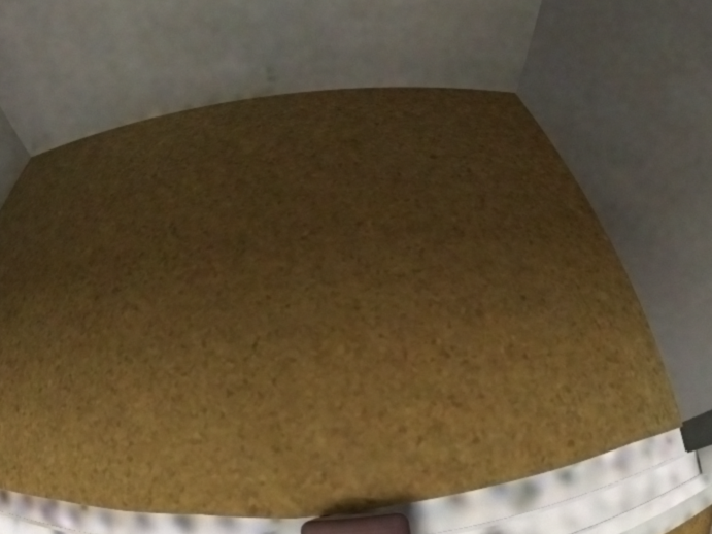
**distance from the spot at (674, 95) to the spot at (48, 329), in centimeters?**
Straight line: 35.7 cm.

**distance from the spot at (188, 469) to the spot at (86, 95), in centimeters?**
Straight line: 30.4 cm.

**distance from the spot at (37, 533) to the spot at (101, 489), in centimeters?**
Straight line: 5.5 cm.

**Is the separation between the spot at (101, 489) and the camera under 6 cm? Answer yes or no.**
no

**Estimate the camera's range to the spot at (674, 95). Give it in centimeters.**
Its depth is about 12.9 cm.

